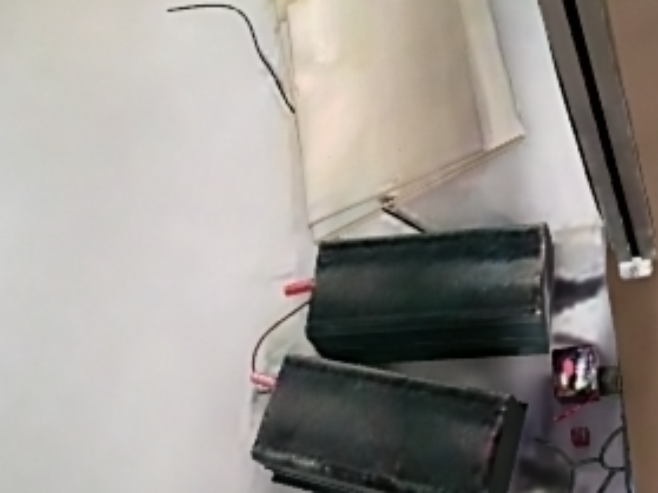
Query: How far is pixel [208, 175] from me, looking through this camera?
a. 4 ft b. 2 ft
Result: a.
Query: How far is pixel [45, 362] from me, looking through this camera?
a. 7 ft b. 4 ft
Result: b.
Query: How far is pixel [45, 79] from me, looking through this camera?
a. 3 ft b. 5 ft
Result: b.
Query: How far is pixel [277, 123] from me, looking through this camera?
a. 3 ft b. 4 ft c. 6 ft
Result: b.
Query: How far is pixel [154, 135] from me, looking through this camera?
a. 7 ft b. 11 ft c. 4 ft
Result: c.
Query: How far is pixel [529, 34] from me, looking through this camera?
a. 4 ft b. 8 ft
Result: a.
Query: Depth estimate for pixel [201, 359], please.
a. 2 ft b. 4 ft c. 6 ft
Result: b.
